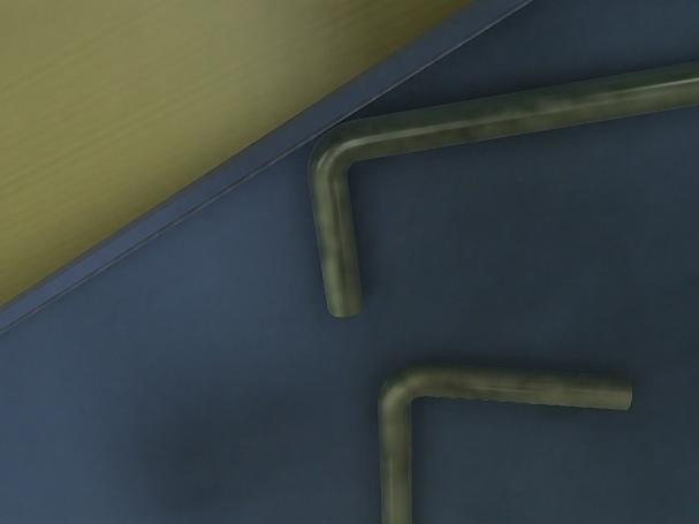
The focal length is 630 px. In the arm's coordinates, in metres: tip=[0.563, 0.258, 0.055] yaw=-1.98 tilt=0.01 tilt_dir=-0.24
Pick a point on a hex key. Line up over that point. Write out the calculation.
Hex key: at (462, 386)
Spot straight below the gripper: (389, 493)
Error right in the picture ≈ 0.011 m
Error up in the picture ≈ 0.022 m
Picture right, in the arm's axes = (cos(yaw), sin(yaw)) = (cos(-1.98), sin(-1.98)) = (-0.398, -0.917)
Picture up, in the arm's axes = (-sin(yaw), cos(yaw)) = (0.917, -0.398)
Move = error right × picture right + error up × picture up = 0.011 × (-0.398, -0.917) + 0.022 × (0.917, -0.398) = (0.016, -0.019) m
Target = tip + move = (0.563, 0.258) + (0.016, -0.019) = (0.579, 0.239) m
Distance to move = √(0.016² + (-0.019)²) = 0.025 m
Lined up before moving (within 0.02 m)? 0.025 ≥ 0.02, so no
